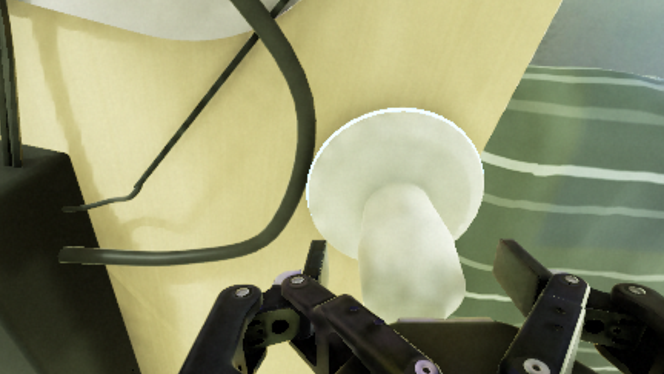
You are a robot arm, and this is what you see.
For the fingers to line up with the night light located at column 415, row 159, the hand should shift 8 millimetres right.
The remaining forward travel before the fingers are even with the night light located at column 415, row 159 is 35 millimetres.
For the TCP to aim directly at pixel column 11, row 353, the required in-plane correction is 274 millimetres left and 91 millimetres down.
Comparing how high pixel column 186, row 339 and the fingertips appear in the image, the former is lower.
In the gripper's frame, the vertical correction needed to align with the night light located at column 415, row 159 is 42 millimetres up.
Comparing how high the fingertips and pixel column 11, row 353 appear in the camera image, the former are higher.
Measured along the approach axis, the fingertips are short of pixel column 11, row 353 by 16 millimetres.
